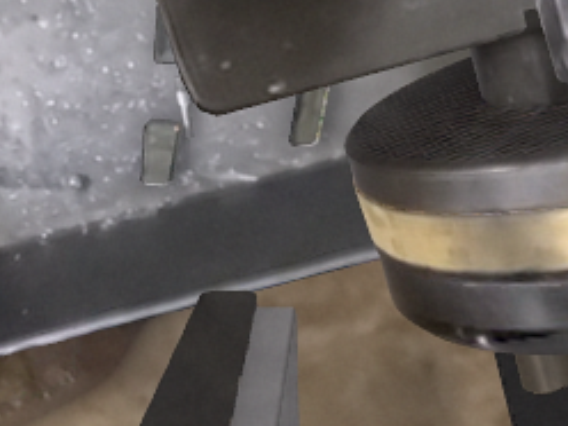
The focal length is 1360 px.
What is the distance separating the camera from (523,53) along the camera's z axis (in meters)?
0.315

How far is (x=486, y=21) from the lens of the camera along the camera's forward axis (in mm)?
312

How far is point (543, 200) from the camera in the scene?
282 millimetres

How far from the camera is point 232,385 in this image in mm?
90

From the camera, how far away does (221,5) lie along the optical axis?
0.318 metres

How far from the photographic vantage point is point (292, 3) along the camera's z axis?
1.036 feet

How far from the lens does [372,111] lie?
0.371 metres

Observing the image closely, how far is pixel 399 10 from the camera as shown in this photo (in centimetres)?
31.4

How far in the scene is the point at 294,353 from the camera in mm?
101
